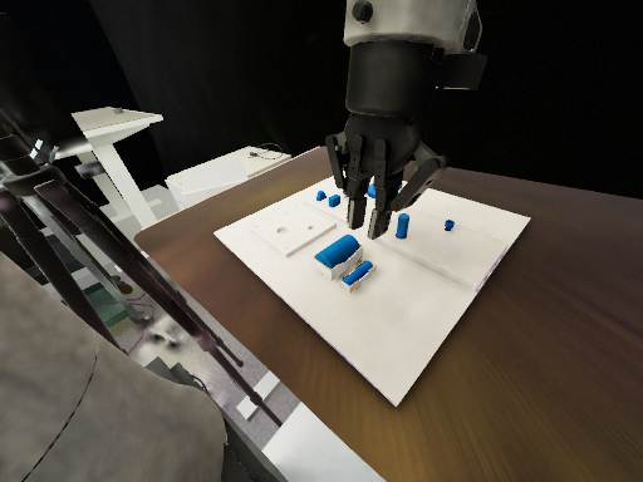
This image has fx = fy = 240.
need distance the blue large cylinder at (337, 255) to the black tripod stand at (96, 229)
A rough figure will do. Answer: As the crow flies, the blue large cylinder at (337, 255) to the black tripod stand at (96, 229) is 14 inches.
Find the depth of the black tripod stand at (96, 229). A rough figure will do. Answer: Measured from the camera, the black tripod stand at (96, 229) is 14 inches away.
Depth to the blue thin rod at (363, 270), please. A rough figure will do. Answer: The blue thin rod at (363, 270) is at a depth of 13 inches.
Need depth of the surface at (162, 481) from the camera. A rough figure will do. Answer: The range from the camera to the surface at (162, 481) is 5 inches.
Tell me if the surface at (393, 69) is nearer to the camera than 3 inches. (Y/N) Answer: N
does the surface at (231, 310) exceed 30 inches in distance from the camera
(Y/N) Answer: N
